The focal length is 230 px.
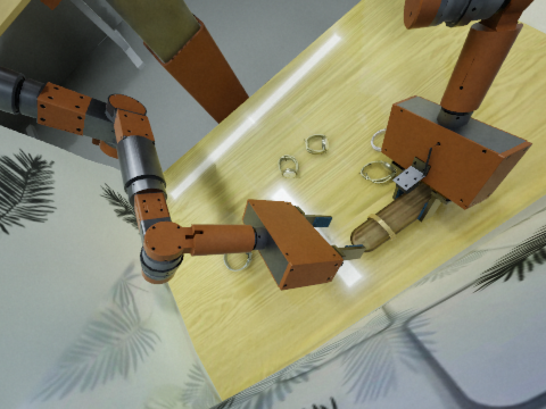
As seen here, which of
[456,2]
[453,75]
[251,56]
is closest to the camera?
[456,2]

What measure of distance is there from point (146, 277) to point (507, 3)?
473 millimetres

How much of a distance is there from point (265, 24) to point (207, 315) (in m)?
1.949

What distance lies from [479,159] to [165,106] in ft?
6.686

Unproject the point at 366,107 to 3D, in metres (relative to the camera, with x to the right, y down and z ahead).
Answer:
(0.223, -0.231, 0.549)

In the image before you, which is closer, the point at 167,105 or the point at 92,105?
the point at 92,105

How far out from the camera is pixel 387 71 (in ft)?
1.813

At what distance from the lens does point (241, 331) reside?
527mm

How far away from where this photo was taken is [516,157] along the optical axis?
257 mm

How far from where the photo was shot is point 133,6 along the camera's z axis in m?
0.444

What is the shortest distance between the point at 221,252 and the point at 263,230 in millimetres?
67

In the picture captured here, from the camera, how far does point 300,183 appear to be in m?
0.559

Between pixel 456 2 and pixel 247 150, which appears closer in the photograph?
pixel 456 2

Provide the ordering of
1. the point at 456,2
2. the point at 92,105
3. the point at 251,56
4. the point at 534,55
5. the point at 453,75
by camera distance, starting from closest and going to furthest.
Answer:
the point at 456,2 < the point at 453,75 < the point at 92,105 < the point at 534,55 < the point at 251,56

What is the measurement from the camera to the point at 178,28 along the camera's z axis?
20.34 inches

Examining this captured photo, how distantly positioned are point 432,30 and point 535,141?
0.330m

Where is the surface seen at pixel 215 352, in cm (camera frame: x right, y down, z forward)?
(-13.4, 34.6, 53.5)

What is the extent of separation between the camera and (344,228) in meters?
0.506

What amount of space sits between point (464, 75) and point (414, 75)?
0.345 metres

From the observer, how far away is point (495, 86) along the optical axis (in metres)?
0.475

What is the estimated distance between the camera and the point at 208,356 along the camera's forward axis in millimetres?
538

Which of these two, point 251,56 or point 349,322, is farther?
point 251,56

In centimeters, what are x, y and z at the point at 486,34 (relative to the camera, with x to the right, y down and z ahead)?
(20.2, -16.1, 21.9)
